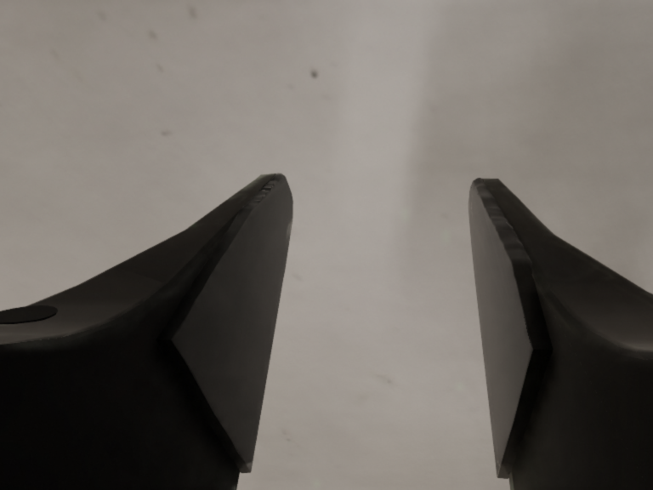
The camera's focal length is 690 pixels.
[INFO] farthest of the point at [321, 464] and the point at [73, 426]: The point at [321, 464].
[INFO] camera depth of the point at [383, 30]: 243 mm.
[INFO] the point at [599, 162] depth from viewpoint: 260 mm.
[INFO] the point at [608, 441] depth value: 62 mm.
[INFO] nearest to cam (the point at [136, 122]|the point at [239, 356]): The point at [239, 356].
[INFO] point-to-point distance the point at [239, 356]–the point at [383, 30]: 161 mm.
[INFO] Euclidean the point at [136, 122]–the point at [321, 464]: 256 mm.
